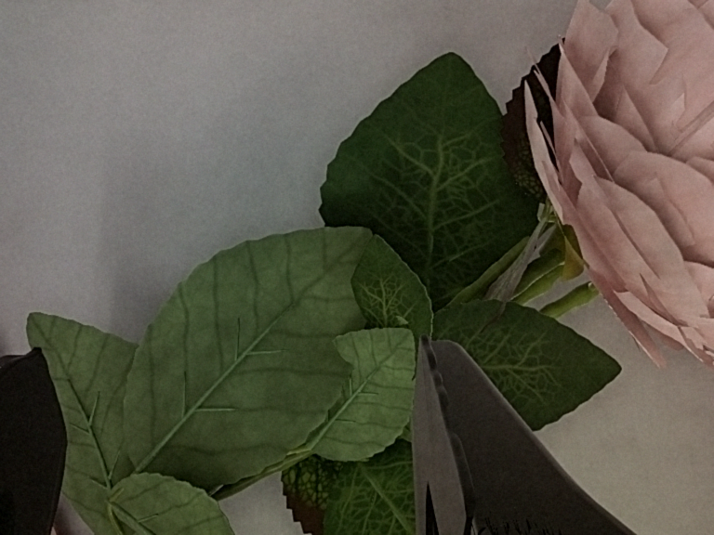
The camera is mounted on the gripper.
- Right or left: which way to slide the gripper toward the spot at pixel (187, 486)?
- Hmm, left.
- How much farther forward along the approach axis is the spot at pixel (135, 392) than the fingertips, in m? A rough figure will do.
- Around 0.04 m forward.
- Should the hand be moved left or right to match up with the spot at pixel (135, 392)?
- From what I can see, left.
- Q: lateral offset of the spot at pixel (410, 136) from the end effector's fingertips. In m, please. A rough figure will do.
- I'd say 0.02 m to the right.
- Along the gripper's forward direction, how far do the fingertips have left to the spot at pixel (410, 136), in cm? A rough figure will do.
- I'd say 7 cm.
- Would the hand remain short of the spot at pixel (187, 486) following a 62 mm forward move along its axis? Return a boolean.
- False
